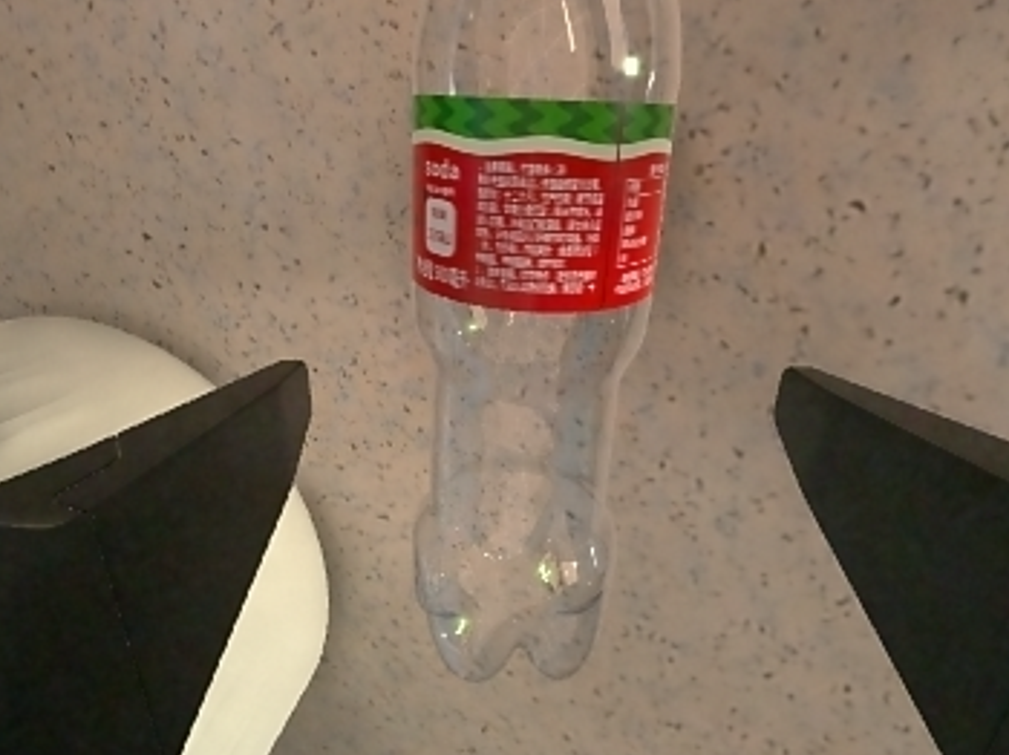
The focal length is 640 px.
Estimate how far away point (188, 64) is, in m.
0.216
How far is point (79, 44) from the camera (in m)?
0.226
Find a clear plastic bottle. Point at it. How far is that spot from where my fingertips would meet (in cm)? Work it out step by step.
Where the fingertips would meet: pixel (544, 396), depth ≈ 10.9 cm
Clear plastic bottle: pixel (529, 292), depth ≈ 13.9 cm
Ahead = object depth − fingertip depth = 13.9 − 10.9 = 3.0 cm
Right of the fingertips ≈ 0.0 cm
Down from the fingertips ≈ -1.9 cm
Straight-line distance = √(ahead² + right² + down²) = √(3.0² + 0.0² + (-1.9)²) = 3.6 cm
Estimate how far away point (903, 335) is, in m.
0.178
